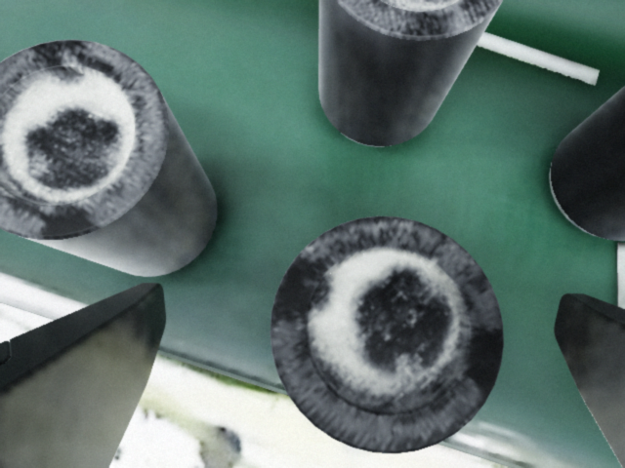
### checking depth order, the surface at (x=340, y=134) or the surface at (x=236, y=400) nearer the camera? Tell me briefly.
The surface at (x=236, y=400), I think.

### checking depth order, the surface at (x=89, y=372) or the surface at (x=512, y=39) nearer the camera? Tell me briefly.
The surface at (x=89, y=372), I think.

### checking depth order, the surface at (x=148, y=162) or the surface at (x=272, y=208) nearer the camera? Tell me briefly.
The surface at (x=148, y=162), I think.

### checking depth order, the long white strip @ (x=583, y=74) or the surface at (x=314, y=458) nearer the camera? Tell me briefly.
The surface at (x=314, y=458), I think.

